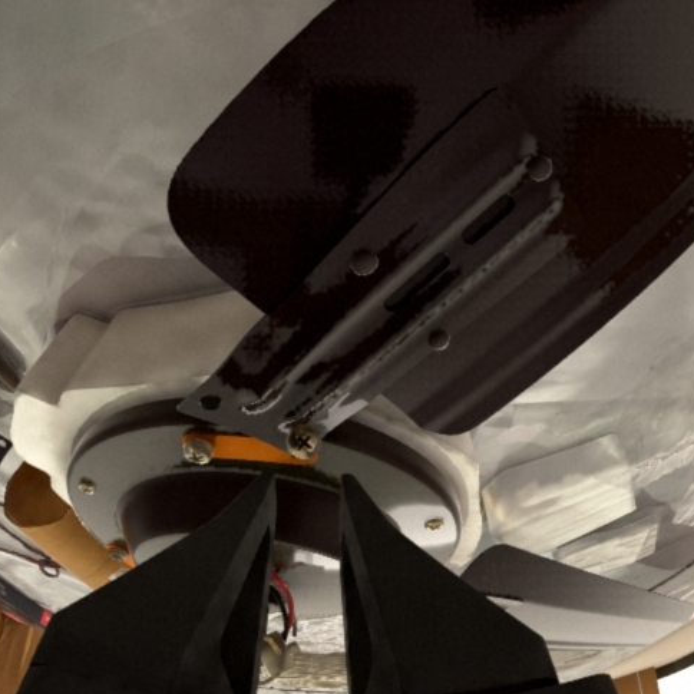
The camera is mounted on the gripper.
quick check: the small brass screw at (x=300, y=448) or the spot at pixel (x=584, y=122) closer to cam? The spot at pixel (x=584, y=122).
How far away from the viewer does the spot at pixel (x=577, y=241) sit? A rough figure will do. Approximately 10 cm.
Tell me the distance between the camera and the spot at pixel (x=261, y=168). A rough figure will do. Approximately 9 cm.
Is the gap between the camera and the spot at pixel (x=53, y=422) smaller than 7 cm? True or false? False.
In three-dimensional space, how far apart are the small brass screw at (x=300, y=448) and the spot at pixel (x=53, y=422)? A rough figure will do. Approximately 11 cm.
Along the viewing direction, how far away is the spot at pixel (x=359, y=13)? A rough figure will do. Approximately 7 cm.
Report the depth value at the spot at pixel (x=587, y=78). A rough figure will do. Approximately 8 cm.
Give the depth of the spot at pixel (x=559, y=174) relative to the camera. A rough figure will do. Approximately 9 cm.
